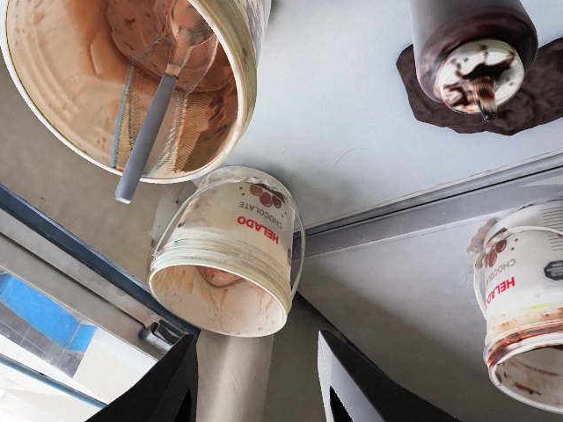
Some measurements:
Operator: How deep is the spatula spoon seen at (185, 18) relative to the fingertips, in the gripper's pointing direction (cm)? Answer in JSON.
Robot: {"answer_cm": 31}
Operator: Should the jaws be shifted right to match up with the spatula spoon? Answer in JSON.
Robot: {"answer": false}
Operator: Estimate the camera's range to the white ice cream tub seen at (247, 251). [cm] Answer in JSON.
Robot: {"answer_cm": 48}
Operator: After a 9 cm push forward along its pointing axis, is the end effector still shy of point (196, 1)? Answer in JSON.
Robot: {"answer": true}
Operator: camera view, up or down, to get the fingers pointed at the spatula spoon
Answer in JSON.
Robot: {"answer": "up"}
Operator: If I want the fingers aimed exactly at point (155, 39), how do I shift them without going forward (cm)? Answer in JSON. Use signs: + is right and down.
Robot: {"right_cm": -9, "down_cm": -10}
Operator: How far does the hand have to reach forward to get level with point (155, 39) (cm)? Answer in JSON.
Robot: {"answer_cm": 35}
